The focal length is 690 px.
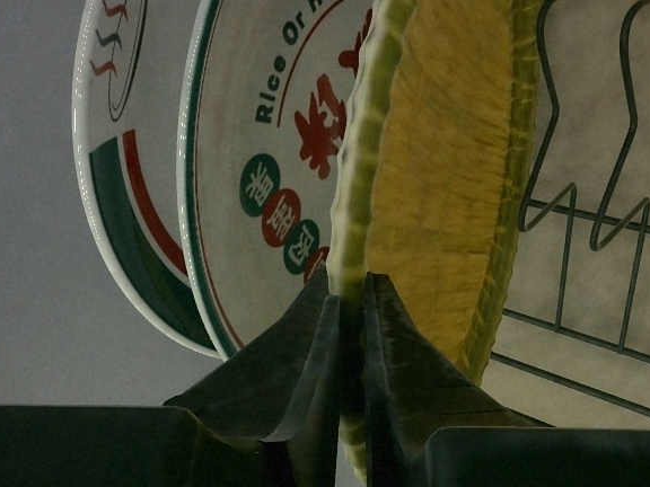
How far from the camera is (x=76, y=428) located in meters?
0.037

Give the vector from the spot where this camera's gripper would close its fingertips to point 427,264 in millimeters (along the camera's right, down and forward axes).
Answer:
(27, 3, 73)

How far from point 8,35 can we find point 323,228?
0.655 ft

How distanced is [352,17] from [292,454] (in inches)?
7.14

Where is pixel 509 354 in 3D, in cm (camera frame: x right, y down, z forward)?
(10.2, 6.1, 37.4)

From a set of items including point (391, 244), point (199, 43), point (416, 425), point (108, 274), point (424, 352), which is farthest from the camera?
point (108, 274)

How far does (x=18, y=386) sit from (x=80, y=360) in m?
0.026

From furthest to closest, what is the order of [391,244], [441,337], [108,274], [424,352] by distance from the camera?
[108,274] → [441,337] → [391,244] → [424,352]

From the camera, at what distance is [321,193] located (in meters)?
0.230

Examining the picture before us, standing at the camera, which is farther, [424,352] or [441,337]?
[441,337]

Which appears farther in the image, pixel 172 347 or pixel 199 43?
pixel 172 347

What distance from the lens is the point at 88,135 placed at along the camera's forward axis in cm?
18.0

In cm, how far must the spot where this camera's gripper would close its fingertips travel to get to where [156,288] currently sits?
9.5

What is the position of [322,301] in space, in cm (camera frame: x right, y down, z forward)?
(0.0, 1.0, 12.2)

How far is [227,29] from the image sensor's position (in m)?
0.167

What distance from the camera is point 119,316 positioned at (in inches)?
12.39

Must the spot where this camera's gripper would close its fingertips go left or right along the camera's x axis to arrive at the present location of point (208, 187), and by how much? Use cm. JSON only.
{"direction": "left", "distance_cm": 3.5}

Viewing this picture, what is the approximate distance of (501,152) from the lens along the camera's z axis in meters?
0.262

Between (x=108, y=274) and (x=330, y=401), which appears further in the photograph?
(x=108, y=274)

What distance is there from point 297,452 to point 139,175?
0.161 m

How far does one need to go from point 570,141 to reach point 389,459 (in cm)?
26.2

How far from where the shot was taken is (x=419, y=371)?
9.3 cm

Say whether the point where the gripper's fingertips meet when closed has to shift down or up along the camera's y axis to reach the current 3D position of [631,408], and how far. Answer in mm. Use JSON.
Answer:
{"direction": "down", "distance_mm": 65}

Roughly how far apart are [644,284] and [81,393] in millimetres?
254

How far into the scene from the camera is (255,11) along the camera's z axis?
0.181 meters

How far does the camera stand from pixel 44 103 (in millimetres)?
331

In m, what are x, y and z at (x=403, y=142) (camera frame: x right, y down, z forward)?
(0.020, -0.026, 0.178)
